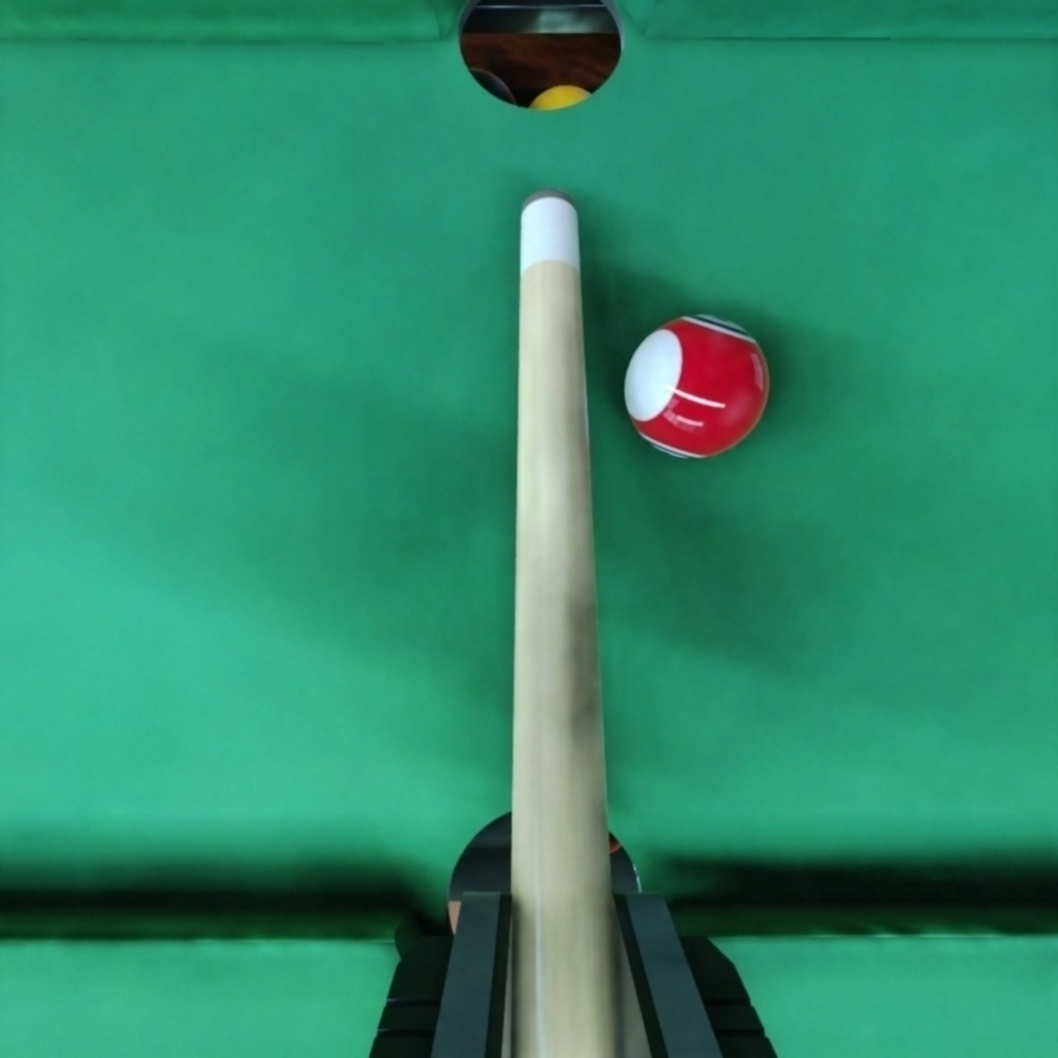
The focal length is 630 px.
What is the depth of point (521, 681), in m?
0.09
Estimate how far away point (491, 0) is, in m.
0.15
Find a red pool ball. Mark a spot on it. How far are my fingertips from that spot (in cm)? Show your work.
Where the fingertips would meet: pixel (563, 998), depth ≈ 8.0 cm
Red pool ball: pixel (703, 376), depth ≈ 10.1 cm
Ahead = object depth − fingertip depth = 10.1 − 8.0 = 2.1 cm
Right of the fingertips ≈ 2.3 cm
Down from the fingertips ≈ -8.4 cm
Distance = √(ahead² + right² + down²) = √(2.1² + 2.3² + (-8.4)²) = 9.0 cm
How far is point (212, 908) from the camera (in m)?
0.11
